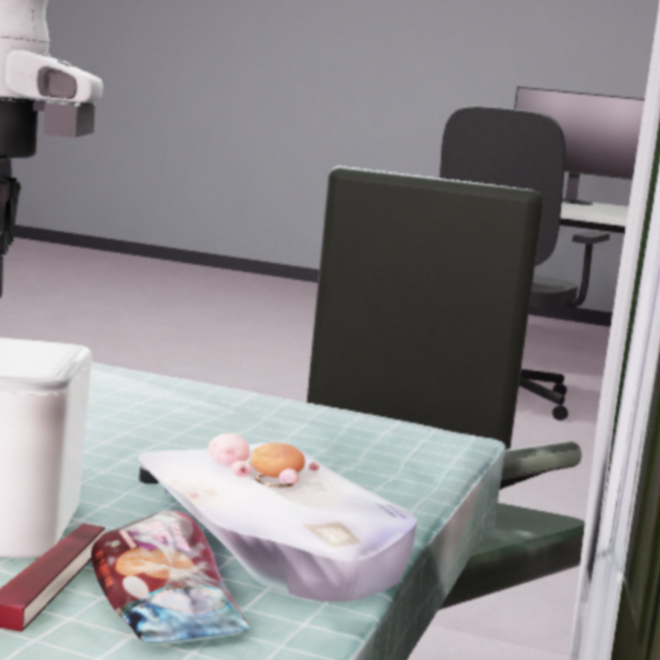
Compare the spot at pixel (653, 455) with the light purple tissue pack at (332, 534): which one is closer to the camera?
That would be the light purple tissue pack at (332, 534).

Compare the snack packet at (149, 558) with the spot at pixel (128, 479): which one is closer to the camera?
That would be the snack packet at (149, 558).

Compare the spot at pixel (637, 199) with the dark red box at (9, 604): which one is closer to the camera?
That would be the dark red box at (9, 604).

Compare the spot at pixel (69, 493) with the spot at pixel (175, 584): which one is closer to the camera?
That would be the spot at pixel (175, 584).

Is the spot at pixel (47, 560) in excess of 400 mm from the lens?
yes

Please report the distance between the lens and the spot at pixel (406, 513).
The spot at pixel (406, 513) sits about 913 mm away.

